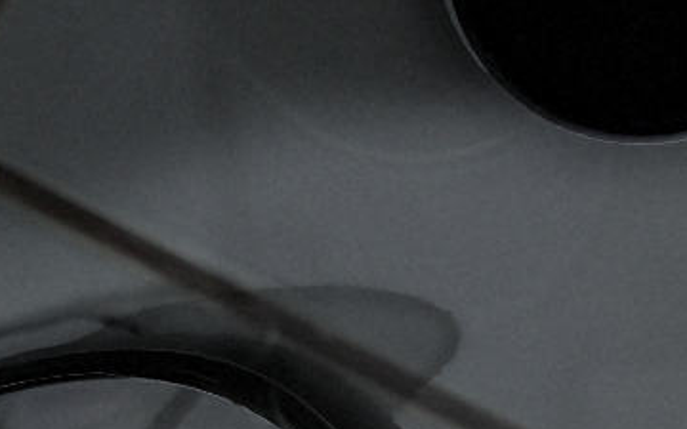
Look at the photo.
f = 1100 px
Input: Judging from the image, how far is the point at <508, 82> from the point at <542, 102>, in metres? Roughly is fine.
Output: 0.01 metres.
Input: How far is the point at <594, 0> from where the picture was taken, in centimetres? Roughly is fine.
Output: 18 centimetres.
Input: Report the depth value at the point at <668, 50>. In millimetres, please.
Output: 186 millimetres.
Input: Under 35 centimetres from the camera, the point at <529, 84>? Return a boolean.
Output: True
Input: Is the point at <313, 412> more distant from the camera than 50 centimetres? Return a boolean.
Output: False
